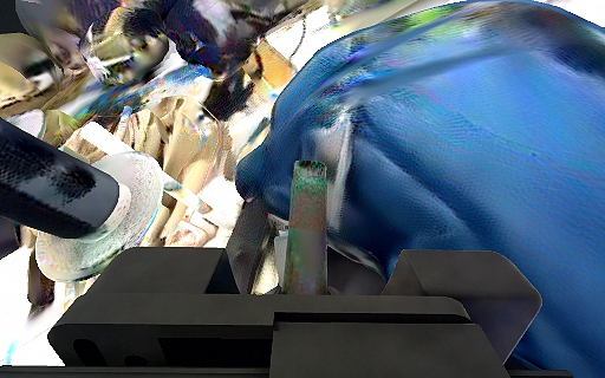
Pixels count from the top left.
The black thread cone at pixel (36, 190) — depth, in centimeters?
16.5
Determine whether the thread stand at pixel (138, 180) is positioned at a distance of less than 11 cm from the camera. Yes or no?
no
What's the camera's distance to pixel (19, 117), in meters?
0.277
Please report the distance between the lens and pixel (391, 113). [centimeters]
23.1
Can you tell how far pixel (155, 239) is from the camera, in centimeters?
44.3
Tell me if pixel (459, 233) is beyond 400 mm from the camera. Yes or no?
no
